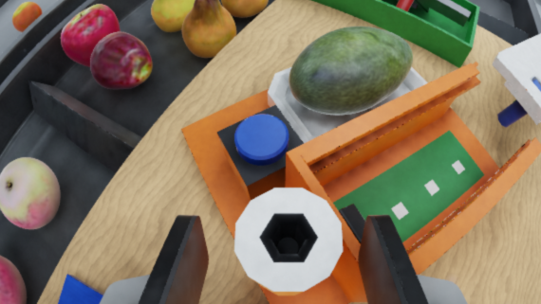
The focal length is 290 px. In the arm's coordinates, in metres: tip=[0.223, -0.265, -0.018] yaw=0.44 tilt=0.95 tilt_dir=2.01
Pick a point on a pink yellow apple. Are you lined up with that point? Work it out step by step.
Pink yellow apple: pixel (33, 183)
Spot straight below the gripper: (283, 240)
Gap right in the image ≈ -0.253 m
Gap up in the image ≈ 0.061 m
Image right, in the arm's axes = (cos(yaw), sin(yaw)) = (cos(0.44), sin(0.44)) = (0.905, 0.426)
Image up, in the arm's axes = (-sin(yaw), cos(yaw)) = (-0.426, 0.905)
Move = gap right × image right + gap up × image up = -0.253 × (0.905, 0.426) + 0.061 × (-0.426, 0.905) = (-0.255, -0.053) m
New position = tip + move = (0.223, -0.265) + (-0.255, -0.053) = (-0.032, -0.318) m
Distance to move = √((-0.255)² + (-0.053)²) = 0.260 m
Lined up (within 0.02 m)? 0.260 ≥ 0.02, so no
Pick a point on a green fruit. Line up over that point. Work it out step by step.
Green fruit: pixel (382, 62)
Spot straight below the gripper: (283, 240)
Gap right in the image ≈ 0.061 m
Gap up in the image ≈ 0.108 m
Image right, in the arm's axes = (cos(yaw), sin(yaw)) = (cos(0.44), sin(0.44)) = (0.905, 0.426)
Image up, in the arm's axes = (-sin(yaw), cos(yaw)) = (-0.426, 0.905)
Move = gap right × image right + gap up × image up = 0.061 × (0.905, 0.426) + 0.108 × (-0.426, 0.905) = (0.009, 0.124) m
New position = tip + move = (0.223, -0.265) + (0.009, 0.124) = (0.232, -0.141) m
Distance to move = √(0.009² + 0.124²) = 0.124 m
Lined up before the move (within 0.02 m)? 0.124 ≥ 0.02, so no
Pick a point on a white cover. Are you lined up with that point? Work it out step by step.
White cover: pixel (521, 60)
Spot straight below the gripper: (283, 240)
Gap right in the image ≈ 0.170 m
Gap up in the image ≈ 0.114 m
Image right, in the arm's axes = (cos(yaw), sin(yaw)) = (cos(0.44), sin(0.44)) = (0.905, 0.426)
Image up, in the arm's axes = (-sin(yaw), cos(yaw)) = (-0.426, 0.905)
Move = gap right × image right + gap up × image up = 0.170 × (0.905, 0.426) + 0.114 × (-0.426, 0.905) = (0.105, 0.176) m
New position = tip + move = (0.223, -0.265) + (0.105, 0.176) = (0.328, -0.089) m
Distance to move = √(0.105² + 0.176²) = 0.205 m
Lined up (within 0.02 m)? 0.205 ≥ 0.02, so no
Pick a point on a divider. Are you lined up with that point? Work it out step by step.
Divider: pixel (83, 119)
Spot straight below the gripper: (283, 240)
Gap right in the image ≈ -0.223 m
Gap up in the image ≈ 0.146 m
Image right, in the arm's axes = (cos(yaw), sin(yaw)) = (cos(0.44), sin(0.44)) = (0.905, 0.426)
Image up, in the arm's axes = (-sin(yaw), cos(yaw)) = (-0.426, 0.905)
Move = gap right × image right + gap up × image up = -0.223 × (0.905, 0.426) + 0.146 × (-0.426, 0.905) = (-0.264, 0.037) m
New position = tip + move = (0.223, -0.265) + (-0.264, 0.037) = (-0.041, -0.228) m
Distance to move = √((-0.264)² + 0.037²) = 0.267 m
Lined up (within 0.02 m)? 0.267 ≥ 0.02, so no
